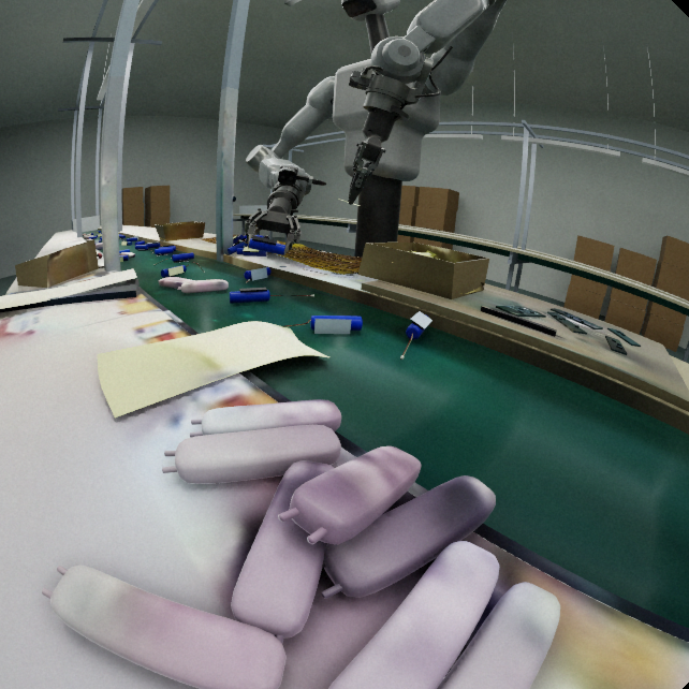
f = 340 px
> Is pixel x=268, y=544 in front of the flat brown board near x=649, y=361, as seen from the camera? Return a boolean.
true
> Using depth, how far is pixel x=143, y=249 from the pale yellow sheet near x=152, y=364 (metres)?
I'd say 1.155 m.
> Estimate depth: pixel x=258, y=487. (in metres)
Pixel x=258, y=487 sits about 0.165 m away.
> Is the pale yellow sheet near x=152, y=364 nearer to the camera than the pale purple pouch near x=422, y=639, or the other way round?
That's the pale purple pouch.
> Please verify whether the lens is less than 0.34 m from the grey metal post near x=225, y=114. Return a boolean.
false
